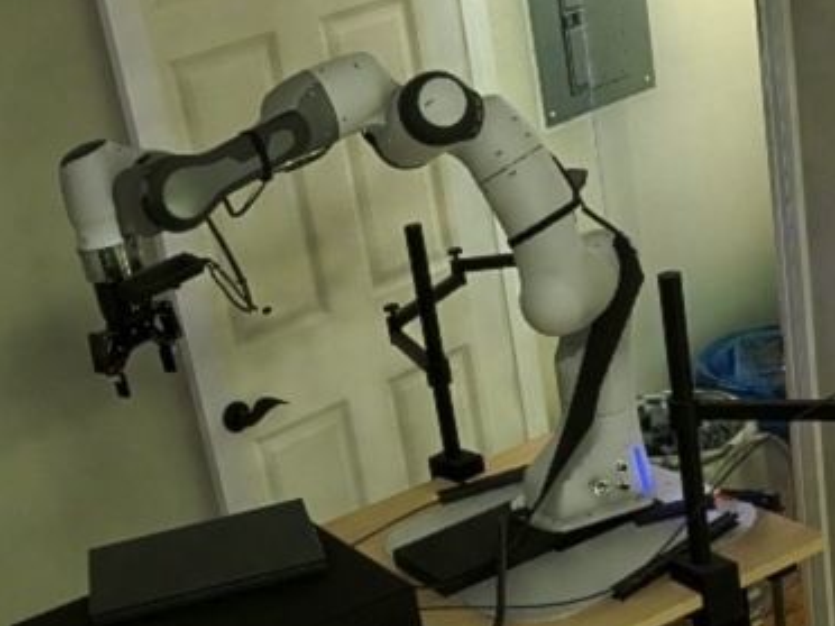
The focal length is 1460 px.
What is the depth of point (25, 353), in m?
2.880
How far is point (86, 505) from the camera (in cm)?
302.5
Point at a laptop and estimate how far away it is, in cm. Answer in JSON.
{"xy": [173, 580], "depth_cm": 208.9}
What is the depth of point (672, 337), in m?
1.860
